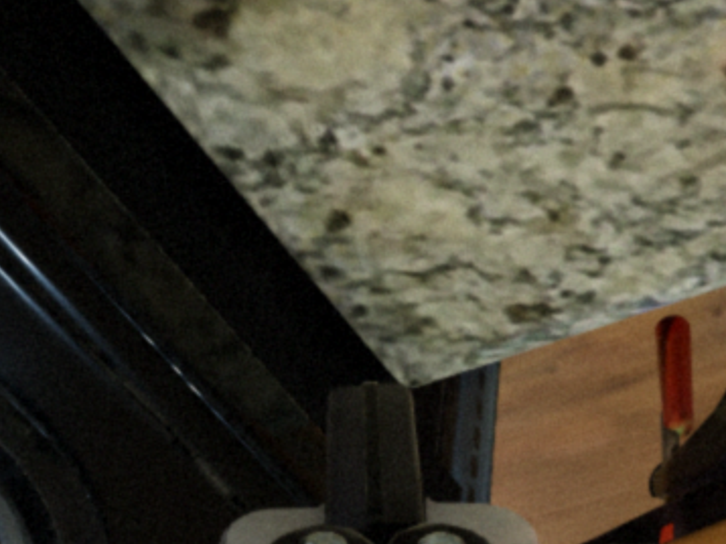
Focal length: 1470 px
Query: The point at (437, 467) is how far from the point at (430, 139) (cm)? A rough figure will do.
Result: About 12 centimetres
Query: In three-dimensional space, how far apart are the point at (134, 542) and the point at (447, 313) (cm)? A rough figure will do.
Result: About 11 centimetres
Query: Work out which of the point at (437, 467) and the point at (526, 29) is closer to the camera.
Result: The point at (526, 29)
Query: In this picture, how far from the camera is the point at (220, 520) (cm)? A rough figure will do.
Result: About 40 centimetres
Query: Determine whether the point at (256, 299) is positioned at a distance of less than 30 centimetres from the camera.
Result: No
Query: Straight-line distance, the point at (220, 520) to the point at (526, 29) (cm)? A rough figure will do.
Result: About 16 centimetres
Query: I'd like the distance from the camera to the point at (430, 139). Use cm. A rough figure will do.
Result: About 37 centimetres
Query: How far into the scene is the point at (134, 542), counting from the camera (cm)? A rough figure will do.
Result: About 41 centimetres
